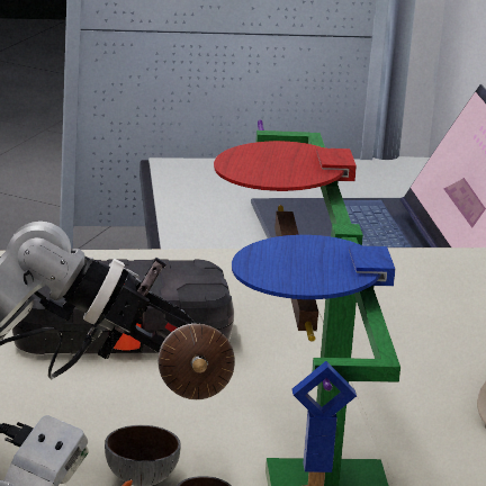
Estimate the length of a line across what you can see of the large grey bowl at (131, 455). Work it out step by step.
True span ~ 7.5 cm
Edge pixels: (104, 455), (180, 455)
Span in pixels = 180 - 104 = 76 px
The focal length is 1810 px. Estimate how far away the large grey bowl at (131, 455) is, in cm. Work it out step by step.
Distance from the camera = focal length * true span / span in pixels = 1810 * 7.5 / 76 = 178.6 cm
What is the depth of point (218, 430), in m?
1.946
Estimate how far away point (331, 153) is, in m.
1.805
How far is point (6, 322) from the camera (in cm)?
173.7
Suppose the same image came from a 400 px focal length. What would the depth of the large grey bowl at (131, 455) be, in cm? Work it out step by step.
Distance from the camera = focal length * true span / span in pixels = 400 * 7.5 / 76 = 39.5 cm
